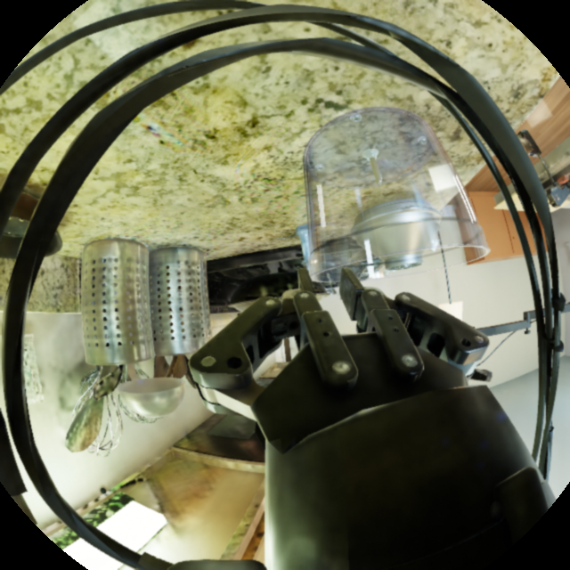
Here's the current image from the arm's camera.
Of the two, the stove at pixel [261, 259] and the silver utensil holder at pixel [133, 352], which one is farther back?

The stove

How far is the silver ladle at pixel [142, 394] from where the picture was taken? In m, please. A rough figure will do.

0.20 meters

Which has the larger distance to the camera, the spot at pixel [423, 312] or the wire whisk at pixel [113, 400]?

The wire whisk at pixel [113, 400]

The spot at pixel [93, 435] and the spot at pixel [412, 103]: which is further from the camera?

The spot at pixel [93, 435]

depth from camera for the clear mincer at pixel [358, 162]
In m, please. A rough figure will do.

0.12 meters

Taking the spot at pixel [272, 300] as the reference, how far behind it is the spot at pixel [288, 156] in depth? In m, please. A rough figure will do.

0.06 meters

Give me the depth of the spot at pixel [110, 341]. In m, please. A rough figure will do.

0.26 meters

